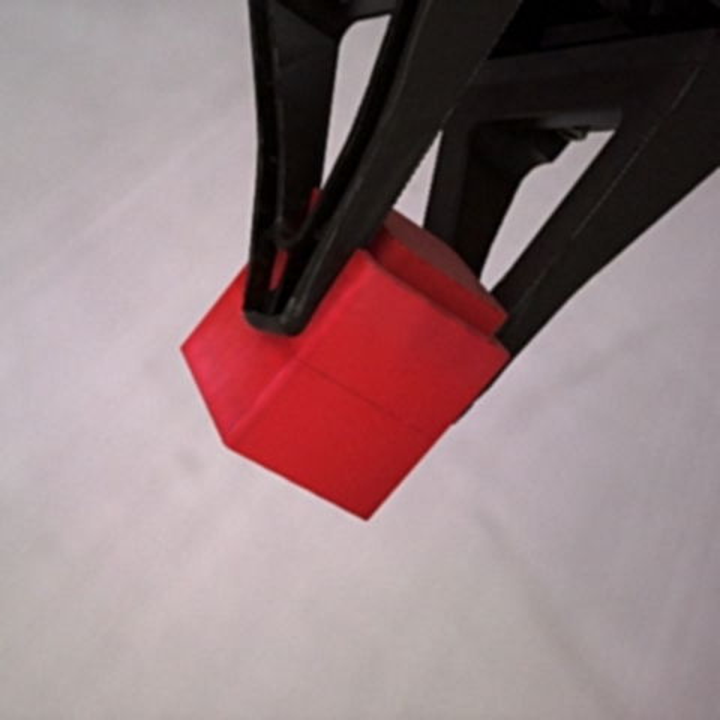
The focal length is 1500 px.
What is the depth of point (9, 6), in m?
0.513
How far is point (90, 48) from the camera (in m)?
0.499
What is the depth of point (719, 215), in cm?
44.2
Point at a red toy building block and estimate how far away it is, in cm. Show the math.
Pixel: (425, 318)
Edge pixels: (249, 458), (439, 240)
Span in pixels = √((439 − 249)² + (458 − 240)²) = 289 px
Real span ≈ 4.8 cm
Depth = focal length × real span / span in pixels = 1500 × 4.8 / 289 = 24.9 cm
